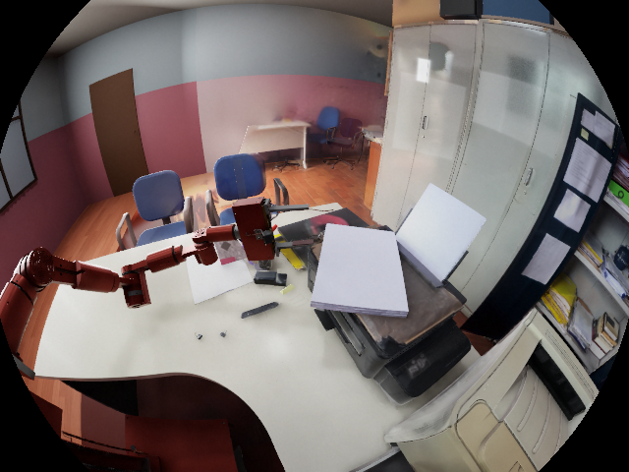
Looking at the small rectangular block @ x=269, y=279 and the printer @ x=404, y=374, what sits nearer the lens is the printer.
Between the white paper @ x=455, y=229 and the blue chair @ x=152, y=206, the nearer to the camera turns out to be the white paper.
Weighing point x=521, y=239 against point x=500, y=379 for camera distance, the nearer is point x=500, y=379.
From where the picture was taken, point x=212, y=258 is about 59.3 cm away.
